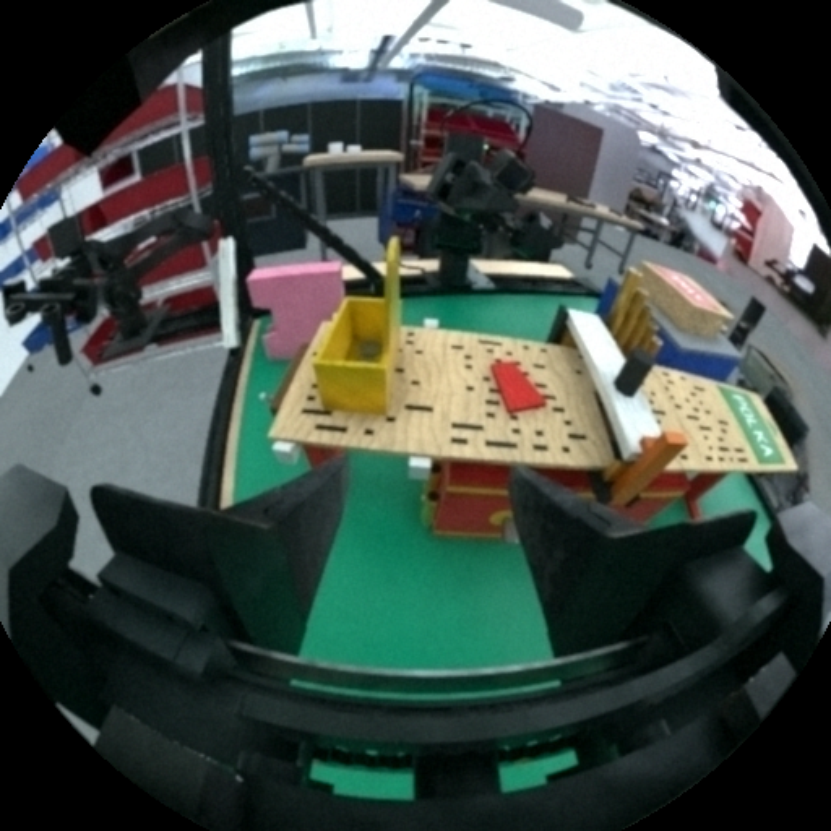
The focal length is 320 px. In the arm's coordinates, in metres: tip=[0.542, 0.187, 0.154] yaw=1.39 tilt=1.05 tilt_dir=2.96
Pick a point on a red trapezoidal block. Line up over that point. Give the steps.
Red trapezoidal block: pixel (505, 378)
Going straight down, the gripper lands at: (410, 578)
Gap right in the image ≈ 0.050 m
Gap up in the image ≈ 0.087 m
Image right, in the arm's axes = (cos(yaw), sin(yaw)) = (cos(1.39), sin(1.39)) = (0.180, 0.984)
Image up, in the arm's axes = (-sin(yaw), cos(yaw)) = (-0.984, 0.180)
Move = gap right × image right + gap up × image up = 0.050 × (0.180, 0.984) + 0.087 × (-0.984, 0.180) = (-0.077, 0.065) m
Goal = tip + move = (0.542, 0.187) + (-0.077, 0.065) = (0.465, 0.252) m
Length of the move = √((-0.077)² + 0.065²) = 0.101 m
Lined up to begin with (within 0.02 m)? 0.101 ≥ 0.02, so no
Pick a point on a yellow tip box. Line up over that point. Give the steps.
Yellow tip box: pixel (340, 346)
Going straight down, the gripper lands at: (410, 578)
Gap right in the image ≈ -0.052 m
Gap up in the image ≈ 0.093 m
Image right, in the arm's axes = (cos(yaw), sin(yaw)) = (cos(1.39), sin(1.39)) = (0.180, 0.984)
Image up, in the arm's axes = (-sin(yaw), cos(yaw)) = (-0.984, 0.180)
Move = gap right × image right + gap up × image up = -0.052 × (0.180, 0.984) + 0.093 × (-0.984, 0.180) = (-0.101, -0.034) m
Goal = tip + move = (0.542, 0.187) + (-0.101, -0.034) = (0.441, 0.153) m
Length of the move = √((-0.101)² + (-0.034)²) = 0.107 m
Lined up to begin with (within 0.02 m)? 0.107 ≥ 0.02, so no
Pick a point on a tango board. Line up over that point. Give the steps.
Tango board: pixel (666, 310)
Going straight down, the gripper lands at: (410, 578)
Gap right in the image ≈ 0.298 m
Gap up in the image ≈ 0.243 m
Image right, in the arm's axes = (cos(yaw), sin(yaw)) = (cos(1.39), sin(1.39)) = (0.180, 0.984)
Image up, in the arm's axes = (-sin(yaw), cos(yaw)) = (-0.984, 0.180)
Move = gap right × image right + gap up × image up = 0.298 × (0.180, 0.984) + 0.243 × (-0.984, 0.180) = (-0.185, 0.337) m
Goal = tip + move = (0.542, 0.187) + (-0.185, 0.337) = (0.357, 0.524) m
Length of the move = √((-0.185)² + 0.337²) = 0.384 m
Lined up to begin with (within 0.02 m)? 0.384 ≥ 0.02, so no
